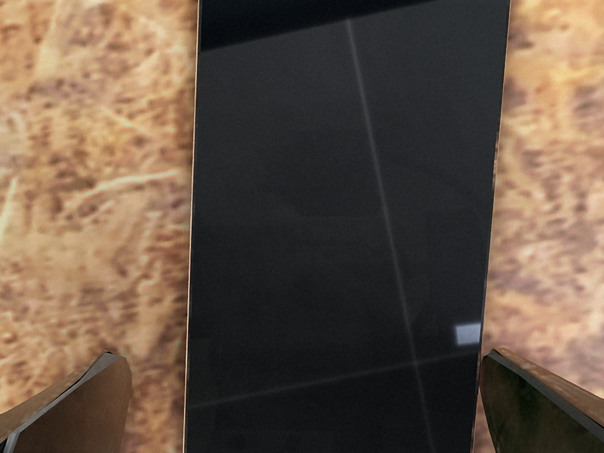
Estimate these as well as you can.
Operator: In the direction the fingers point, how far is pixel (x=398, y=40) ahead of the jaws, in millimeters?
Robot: 45 mm or so.
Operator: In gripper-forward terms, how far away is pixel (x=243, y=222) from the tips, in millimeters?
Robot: It's 20 mm.
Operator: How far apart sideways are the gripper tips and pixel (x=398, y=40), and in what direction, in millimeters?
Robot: Best guess: 23 mm to the right.
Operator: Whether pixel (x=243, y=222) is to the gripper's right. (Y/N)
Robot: N
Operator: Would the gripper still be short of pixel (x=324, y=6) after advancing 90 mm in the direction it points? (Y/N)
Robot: N
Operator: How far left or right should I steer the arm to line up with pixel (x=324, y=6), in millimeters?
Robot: About 6 mm to the right, I think.
